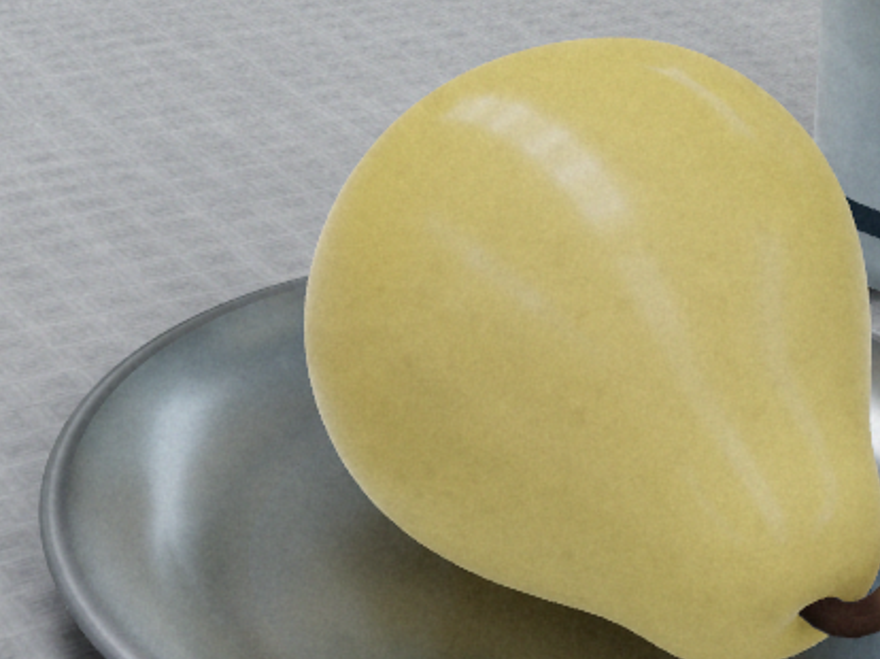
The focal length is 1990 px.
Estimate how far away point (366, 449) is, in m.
0.253
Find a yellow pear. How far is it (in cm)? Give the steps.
Position in the image: (591, 277)
Endpoints: (338, 450), (867, 291)
Size in pixels = √((867 − 338)² + (450 − 291)²) = 552 px
Real size ≈ 7.0 cm
Depth = focal length × real size ÷ size in pixels = 1990 × 7.0 ÷ 552 = 25.2 cm
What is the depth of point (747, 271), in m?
0.238
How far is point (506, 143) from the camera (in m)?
0.241
